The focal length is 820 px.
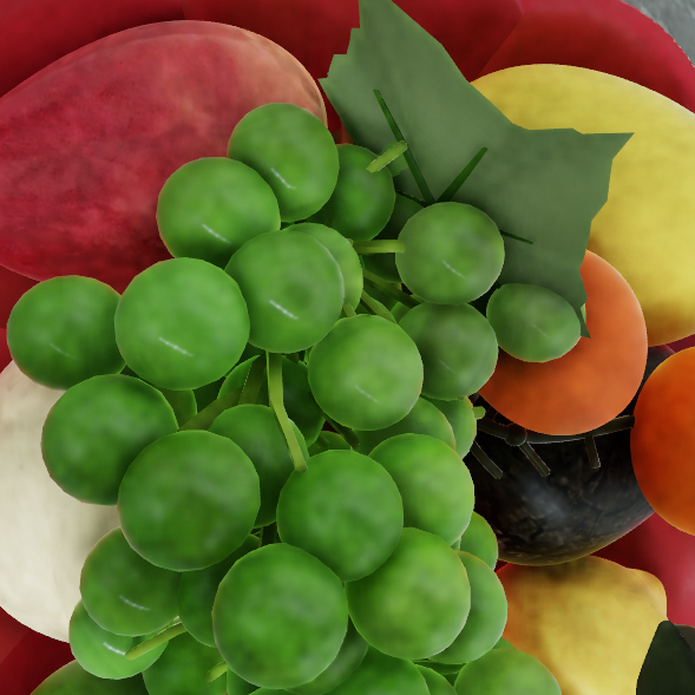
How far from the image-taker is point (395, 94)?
0.12 m

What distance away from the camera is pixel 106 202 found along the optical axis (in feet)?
0.48

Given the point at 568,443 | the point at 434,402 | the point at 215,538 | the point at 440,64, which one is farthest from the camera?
the point at 568,443

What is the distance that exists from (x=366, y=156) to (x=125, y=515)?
0.216ft

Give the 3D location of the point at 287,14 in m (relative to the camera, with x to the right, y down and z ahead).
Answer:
(-0.014, -0.079, 0.195)

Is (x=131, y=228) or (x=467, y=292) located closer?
(x=467, y=292)

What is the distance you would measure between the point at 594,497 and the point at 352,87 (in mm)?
123

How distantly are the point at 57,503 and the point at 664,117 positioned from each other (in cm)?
14.9

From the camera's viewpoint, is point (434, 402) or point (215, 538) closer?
point (215, 538)

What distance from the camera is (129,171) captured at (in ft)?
0.48

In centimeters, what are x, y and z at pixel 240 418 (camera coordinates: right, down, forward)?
(-1.4, 0.9, 10.8)

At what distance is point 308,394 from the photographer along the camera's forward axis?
0.393 feet

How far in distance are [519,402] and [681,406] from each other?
0.131 feet

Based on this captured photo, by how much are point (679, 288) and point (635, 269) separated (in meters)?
0.01

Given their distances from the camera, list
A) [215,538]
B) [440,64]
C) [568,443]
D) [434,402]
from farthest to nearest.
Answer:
[568,443] > [434,402] > [440,64] > [215,538]

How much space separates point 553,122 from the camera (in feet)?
0.58

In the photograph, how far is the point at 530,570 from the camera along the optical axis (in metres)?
0.22

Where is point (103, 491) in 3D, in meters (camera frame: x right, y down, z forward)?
(-0.029, 0.017, 0.099)

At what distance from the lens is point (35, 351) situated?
10.9cm

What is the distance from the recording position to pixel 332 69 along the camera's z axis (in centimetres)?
12.5

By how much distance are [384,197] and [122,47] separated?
0.06 m

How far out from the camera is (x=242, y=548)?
12.0 centimetres

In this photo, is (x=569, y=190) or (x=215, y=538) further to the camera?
(x=569, y=190)
